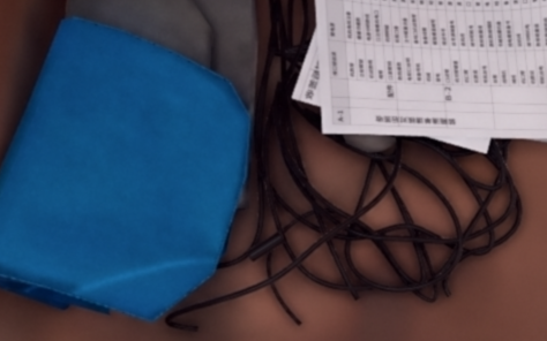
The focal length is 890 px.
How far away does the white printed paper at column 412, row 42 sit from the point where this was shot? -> 988 mm
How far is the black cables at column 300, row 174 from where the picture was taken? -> 979 mm
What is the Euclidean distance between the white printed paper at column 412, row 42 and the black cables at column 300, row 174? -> 192 mm
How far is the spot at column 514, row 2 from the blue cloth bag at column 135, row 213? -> 477 mm
